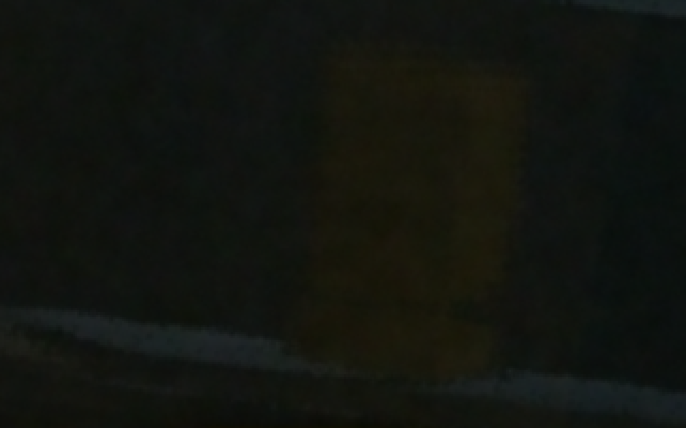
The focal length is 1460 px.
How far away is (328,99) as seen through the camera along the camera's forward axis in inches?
7.50

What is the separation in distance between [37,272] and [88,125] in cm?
2.5

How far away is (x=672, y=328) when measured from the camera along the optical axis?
0.656 feet

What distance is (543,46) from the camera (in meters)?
0.18

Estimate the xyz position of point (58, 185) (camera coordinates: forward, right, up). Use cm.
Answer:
(20.0, -3.9, 0.4)

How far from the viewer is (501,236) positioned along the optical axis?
19.7 centimetres

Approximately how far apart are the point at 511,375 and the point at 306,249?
34mm

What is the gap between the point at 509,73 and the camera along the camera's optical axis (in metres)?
0.19

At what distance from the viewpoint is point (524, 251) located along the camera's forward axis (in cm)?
19.7

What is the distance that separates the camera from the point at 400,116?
190 mm

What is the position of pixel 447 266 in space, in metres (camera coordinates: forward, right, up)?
(0.200, 0.014, -0.007)

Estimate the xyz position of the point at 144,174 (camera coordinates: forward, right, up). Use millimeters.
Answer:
(198, -27, 5)

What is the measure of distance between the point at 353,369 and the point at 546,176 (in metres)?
0.04

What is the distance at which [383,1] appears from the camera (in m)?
0.18

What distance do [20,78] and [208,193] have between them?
0.095ft

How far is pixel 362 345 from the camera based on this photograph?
20.6 cm
